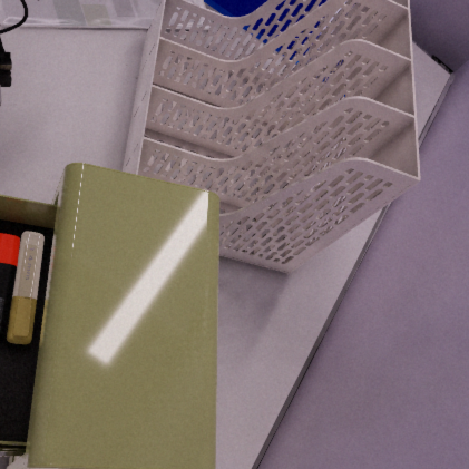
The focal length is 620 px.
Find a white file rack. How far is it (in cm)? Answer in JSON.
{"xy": [379, 87], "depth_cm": 75.8}
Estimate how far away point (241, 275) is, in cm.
84.8
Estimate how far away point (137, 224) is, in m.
0.590
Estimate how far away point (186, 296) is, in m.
0.584
